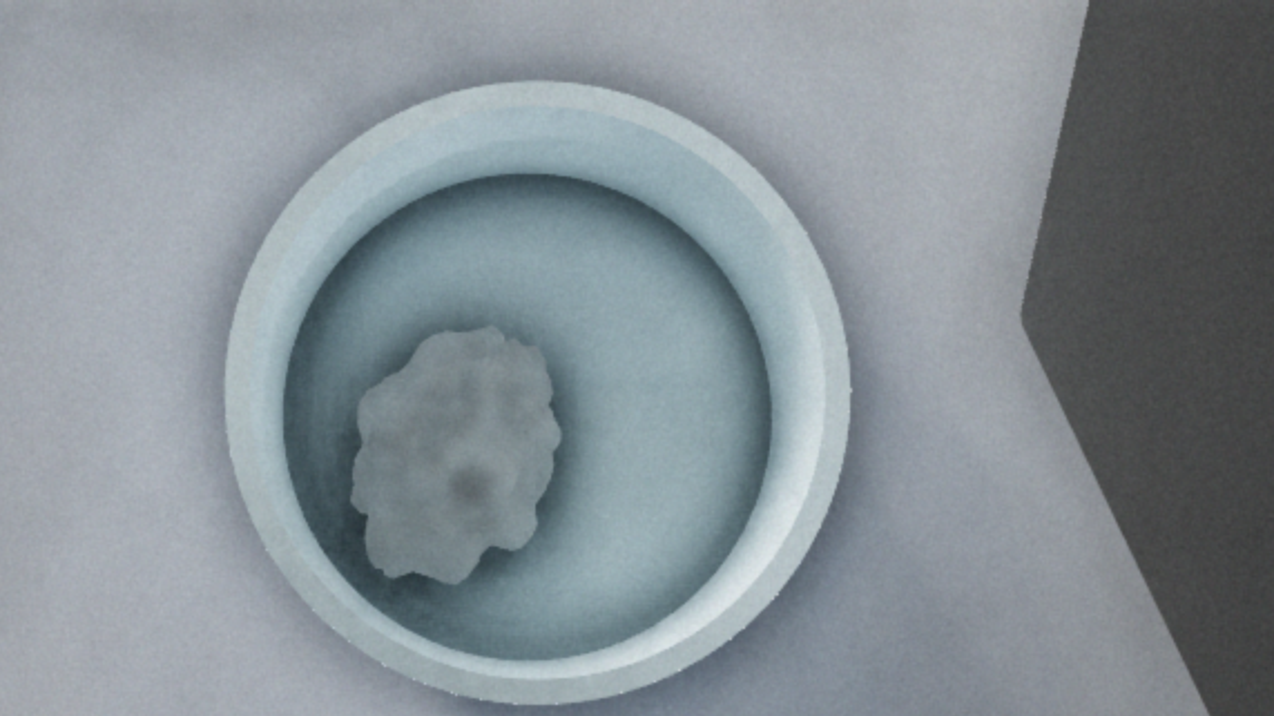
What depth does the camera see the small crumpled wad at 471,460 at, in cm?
11.6 cm

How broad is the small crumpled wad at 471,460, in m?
0.013 m

